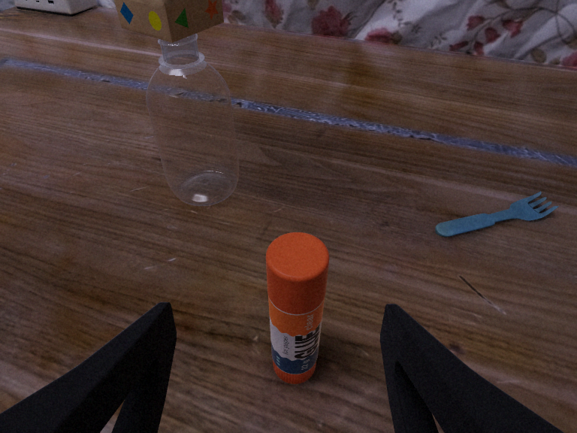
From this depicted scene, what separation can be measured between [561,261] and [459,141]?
0.167 m

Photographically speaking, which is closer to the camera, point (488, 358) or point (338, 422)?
point (338, 422)

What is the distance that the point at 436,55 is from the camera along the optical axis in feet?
1.912

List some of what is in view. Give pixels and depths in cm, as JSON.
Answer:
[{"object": "blue toy fork", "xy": [484, 219], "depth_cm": 31.6}, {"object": "orange glue stick", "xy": [294, 357], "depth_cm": 19.7}, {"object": "clear bottle", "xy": [199, 153], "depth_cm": 28.8}]

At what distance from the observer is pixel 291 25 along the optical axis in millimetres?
657

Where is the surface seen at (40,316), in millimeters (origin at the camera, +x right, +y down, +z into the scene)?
(-165, 66, 253)

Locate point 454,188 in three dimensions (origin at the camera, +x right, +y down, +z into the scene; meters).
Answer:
(0.153, -0.026, 0.351)

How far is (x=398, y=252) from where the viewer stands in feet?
0.967

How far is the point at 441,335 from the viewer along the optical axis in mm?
244

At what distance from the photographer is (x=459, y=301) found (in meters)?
0.262

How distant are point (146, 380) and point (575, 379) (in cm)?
24.8

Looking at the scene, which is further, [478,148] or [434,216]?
[478,148]

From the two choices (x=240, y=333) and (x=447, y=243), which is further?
(x=447, y=243)

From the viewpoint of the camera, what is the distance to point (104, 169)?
1.216 feet

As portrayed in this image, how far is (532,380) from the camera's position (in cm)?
22.3

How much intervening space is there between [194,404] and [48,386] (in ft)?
0.544

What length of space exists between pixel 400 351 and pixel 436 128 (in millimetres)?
387

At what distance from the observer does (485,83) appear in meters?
0.511
